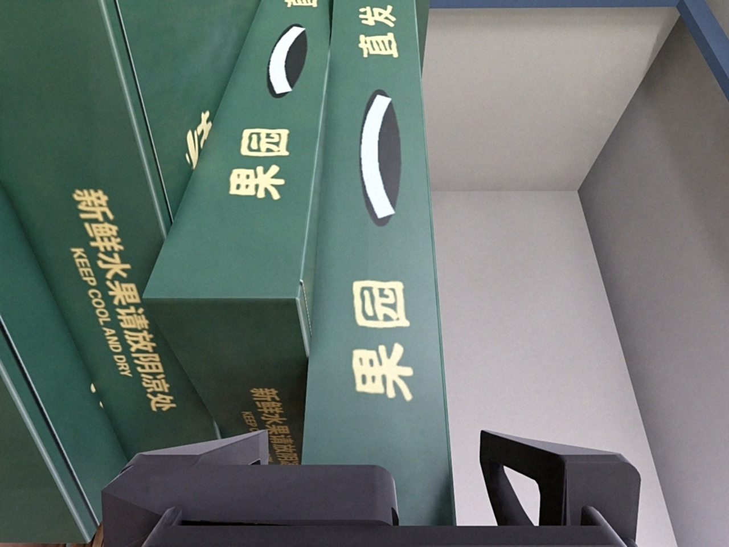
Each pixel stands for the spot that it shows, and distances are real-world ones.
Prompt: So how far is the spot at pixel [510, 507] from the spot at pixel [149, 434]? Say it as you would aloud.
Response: Two hundred twenty-seven millimetres.

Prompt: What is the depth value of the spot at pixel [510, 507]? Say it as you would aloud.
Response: One hundred seventy millimetres.

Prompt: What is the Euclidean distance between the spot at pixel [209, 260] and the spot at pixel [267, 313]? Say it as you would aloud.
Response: Thirty-six millimetres.

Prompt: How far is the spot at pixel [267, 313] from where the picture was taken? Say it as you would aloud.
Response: Two hundred four millimetres.

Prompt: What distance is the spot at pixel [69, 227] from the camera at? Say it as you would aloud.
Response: Two hundred seventeen millimetres.

